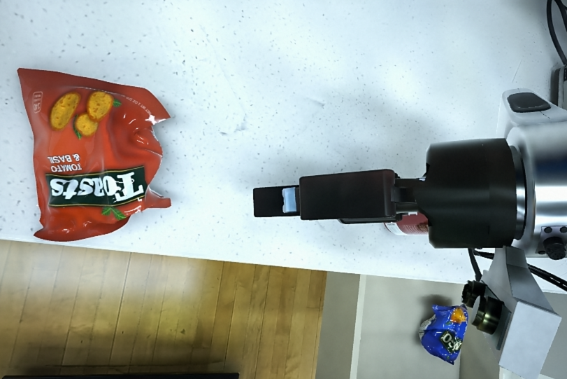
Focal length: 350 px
**What's the length of the vector from the red chip bag at 108,175 to the blue chip bag at 444,332?
[A] 23 cm
[B] 65 cm
[C] 39 cm**
[B] 65 cm

**Grasp planning: width of the blue chip bag at 444,332?
[A] 16 cm
[B] 4 cm
[C] 8 cm**
[C] 8 cm

**How long is the blue chip bag at 444,332?
[A] 6 cm
[B] 11 cm**
[B] 11 cm

**How far does the blue chip bag at 444,332 lie from the point of view of this shot?
[A] 253 cm
[B] 37 cm
[C] 70 cm
[D] 133 cm**
[C] 70 cm

**How far off is the red chip bag at 108,175 from whoever took this picture?
[A] 51 cm
[B] 16 cm
[C] 28 cm
[D] 91 cm**
[C] 28 cm

